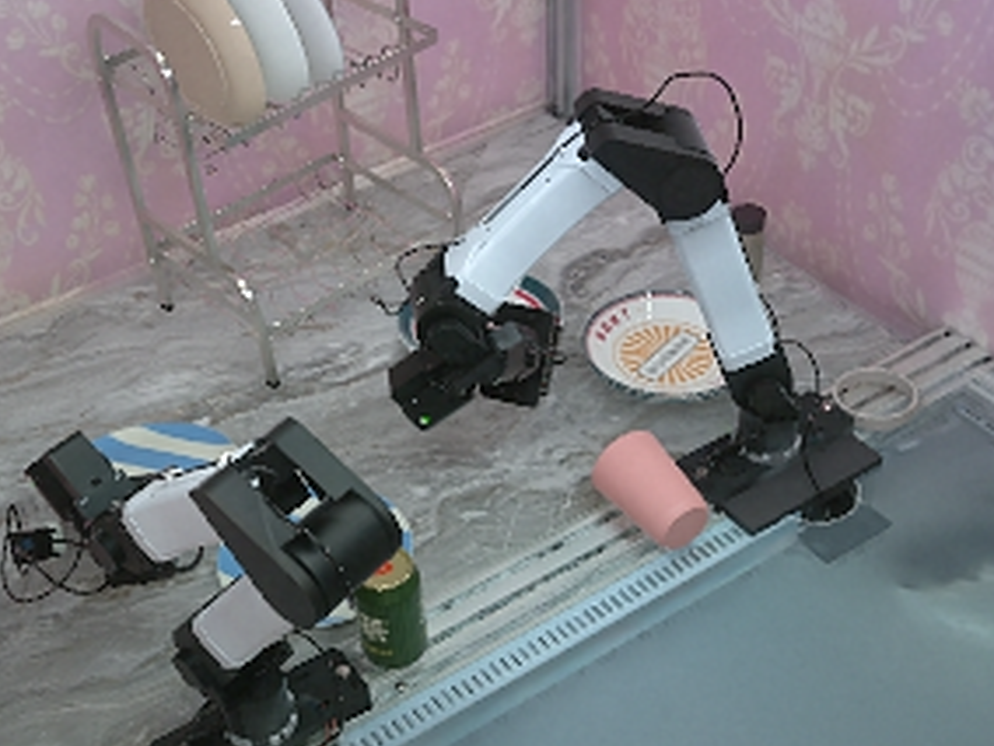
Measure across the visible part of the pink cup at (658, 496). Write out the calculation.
Real size ≈ 12.6 cm
Edge pixels: (609, 446), (697, 535)
Size in pixels = √((697 − 609)² + (535 − 446)²) = 125 px
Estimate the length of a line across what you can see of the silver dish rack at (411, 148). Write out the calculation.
Real size ≈ 36.5 cm
Edge pixels: (136, 221), (416, 103)
Size in pixels = √((416 − 136)² + (221 − 103)²) = 304 px
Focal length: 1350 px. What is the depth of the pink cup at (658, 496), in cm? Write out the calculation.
Distance from the camera = focal length × real size / size in pixels = 1350 × 12.6 / 125 = 136.1 cm
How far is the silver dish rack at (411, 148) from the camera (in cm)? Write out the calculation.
Distance from the camera = focal length × real size / size in pixels = 1350 × 36.5 / 304 = 162.1 cm
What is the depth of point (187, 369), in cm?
163.8
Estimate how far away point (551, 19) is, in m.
1.942
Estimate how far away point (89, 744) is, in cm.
125.4
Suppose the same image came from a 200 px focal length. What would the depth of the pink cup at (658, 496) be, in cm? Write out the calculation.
Distance from the camera = focal length × real size / size in pixels = 200 × 12.6 / 125 = 20.2 cm
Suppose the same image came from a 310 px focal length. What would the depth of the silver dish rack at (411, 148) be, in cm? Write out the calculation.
Distance from the camera = focal length × real size / size in pixels = 310 × 36.5 / 304 = 37.2 cm
